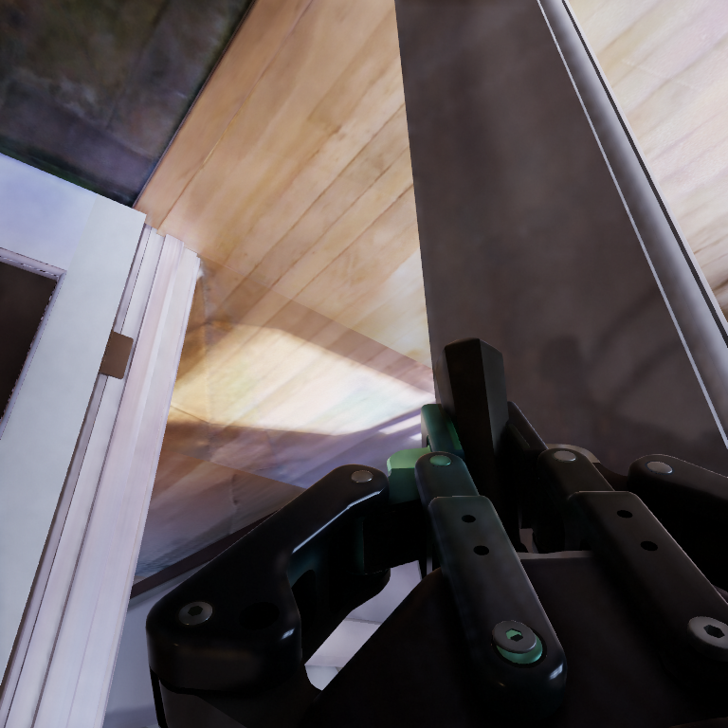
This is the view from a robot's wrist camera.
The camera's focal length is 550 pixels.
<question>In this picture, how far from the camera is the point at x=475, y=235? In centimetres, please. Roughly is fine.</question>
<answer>Approximately 28 cm</answer>
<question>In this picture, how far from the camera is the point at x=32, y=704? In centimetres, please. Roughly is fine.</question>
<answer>Approximately 70 cm</answer>
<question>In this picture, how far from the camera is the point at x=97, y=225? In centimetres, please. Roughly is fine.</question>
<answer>Approximately 103 cm</answer>
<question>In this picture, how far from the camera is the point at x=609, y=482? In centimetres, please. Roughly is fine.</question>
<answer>Approximately 12 cm</answer>
